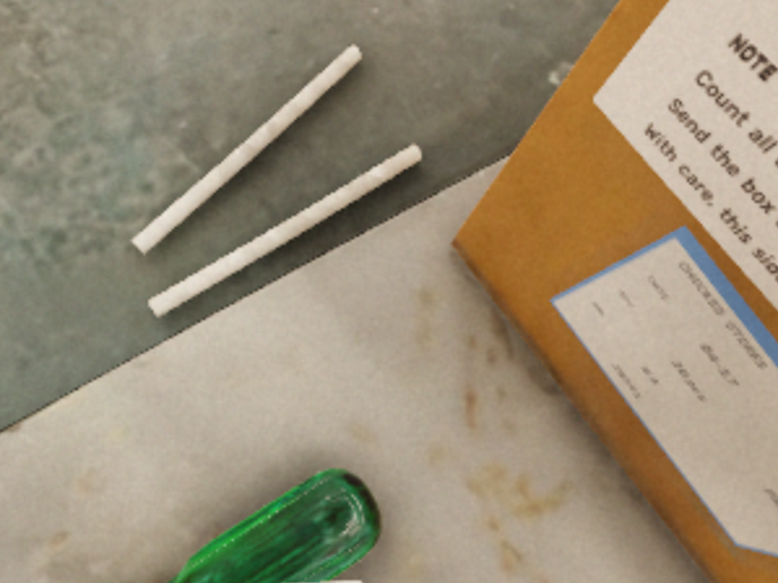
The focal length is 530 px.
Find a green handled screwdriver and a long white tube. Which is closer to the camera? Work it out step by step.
Green handled screwdriver: pixel (349, 516), depth ≈ 12.8 cm
Long white tube: pixel (212, 183), depth ≈ 17.7 cm
Depths: 12.8 < 17.7
Closer: green handled screwdriver
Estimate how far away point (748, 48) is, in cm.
7.4
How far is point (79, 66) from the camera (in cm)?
19.9
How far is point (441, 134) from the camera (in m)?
0.191
